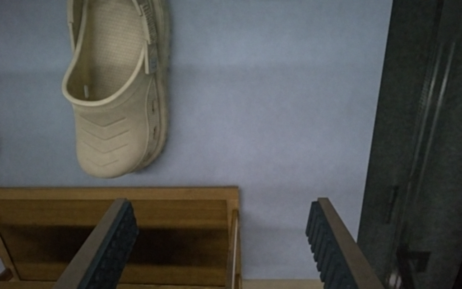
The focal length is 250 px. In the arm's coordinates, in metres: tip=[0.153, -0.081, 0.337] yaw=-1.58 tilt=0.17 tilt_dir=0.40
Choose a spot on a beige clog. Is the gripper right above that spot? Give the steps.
Beige clog: at (116, 58)
Where the gripper would land: (240, 103)
Gap right in the image: about -0.154 m
Gap up in the image: about 0.060 m
Image right, in the arm's axes = (cos(yaw), sin(yaw)) = (cos(-1.58), sin(-1.58)) = (-0.009, -1.000)
Image up, in the arm's axes = (-sin(yaw), cos(yaw)) = (1.000, -0.009)
Move = gap right * image right + gap up * image up = -0.154 * (-0.009, -1.000) + 0.060 * (1.000, -0.009) = (0.061, 0.153) m
Goal = tip + move = (0.153, -0.081) + (0.061, 0.153) = (0.214, 0.072) m
Length of the move = sqrt(0.061^2 + 0.153^2) = 0.165 m
Lined up (within 0.02 m)? 0.165 >= 0.02, so no
